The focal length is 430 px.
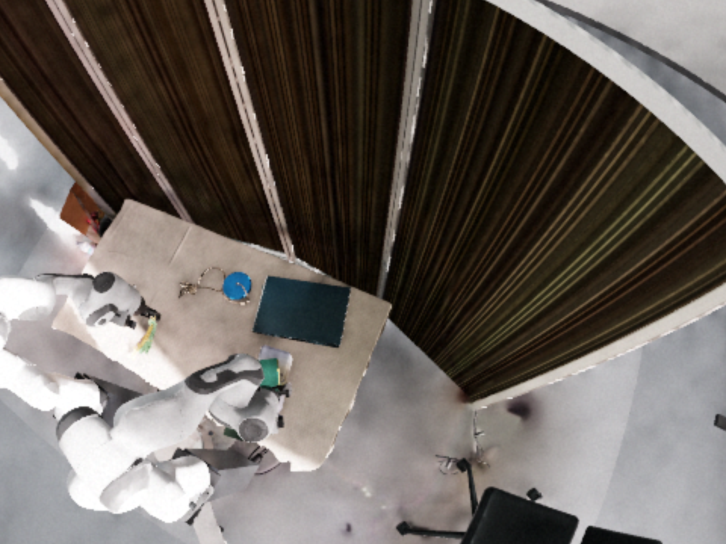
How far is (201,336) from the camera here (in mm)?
1387

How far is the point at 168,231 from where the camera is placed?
1.550 m

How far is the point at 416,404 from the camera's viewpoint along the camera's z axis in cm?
196.6

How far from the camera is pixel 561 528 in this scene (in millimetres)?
1296

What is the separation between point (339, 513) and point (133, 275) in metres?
1.378

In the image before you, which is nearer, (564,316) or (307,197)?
(564,316)

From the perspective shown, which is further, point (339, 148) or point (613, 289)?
point (339, 148)

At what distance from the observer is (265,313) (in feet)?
4.636

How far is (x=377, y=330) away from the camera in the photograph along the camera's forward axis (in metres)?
1.418

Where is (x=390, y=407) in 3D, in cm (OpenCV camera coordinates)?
(14.0, 64.0, 195.7)

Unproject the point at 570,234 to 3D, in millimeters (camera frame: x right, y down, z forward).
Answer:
(413, -76, 780)

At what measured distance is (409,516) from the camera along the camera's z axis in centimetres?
174.7

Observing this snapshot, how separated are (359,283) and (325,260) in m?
0.189

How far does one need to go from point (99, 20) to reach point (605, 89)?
51.31 inches

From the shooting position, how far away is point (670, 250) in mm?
591

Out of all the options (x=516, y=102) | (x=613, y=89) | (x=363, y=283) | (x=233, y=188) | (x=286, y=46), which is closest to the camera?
(x=613, y=89)

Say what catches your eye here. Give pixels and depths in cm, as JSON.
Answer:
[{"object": "dark teal rectangular slab", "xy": [283, 301], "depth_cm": 143.3}]

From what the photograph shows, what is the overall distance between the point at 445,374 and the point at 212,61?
5.519 ft
